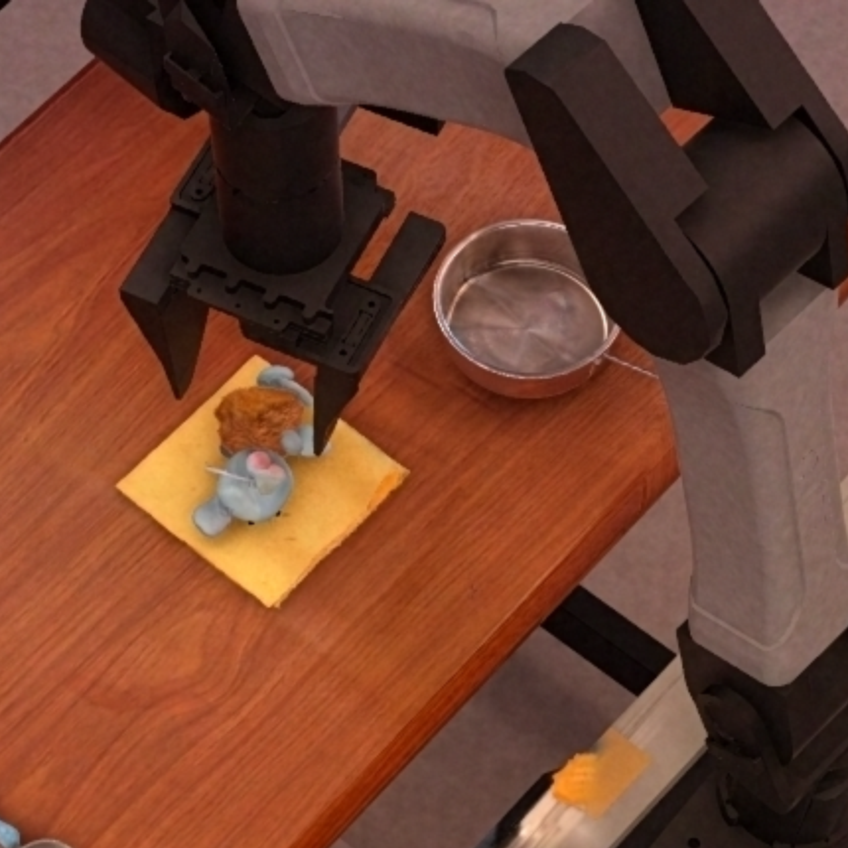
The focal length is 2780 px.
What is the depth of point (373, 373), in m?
1.426
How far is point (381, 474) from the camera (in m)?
1.388
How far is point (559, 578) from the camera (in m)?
1.380
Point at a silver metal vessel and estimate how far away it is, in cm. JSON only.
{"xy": [535, 302], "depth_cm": 144.6}
